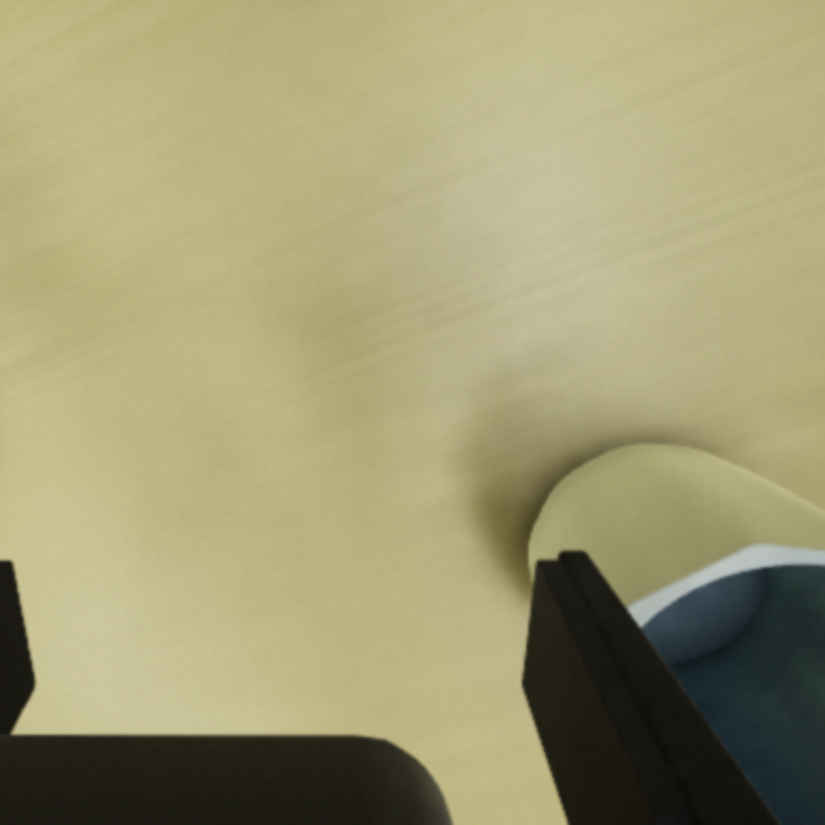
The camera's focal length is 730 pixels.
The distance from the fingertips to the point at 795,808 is one hundred forty-nine millimetres.
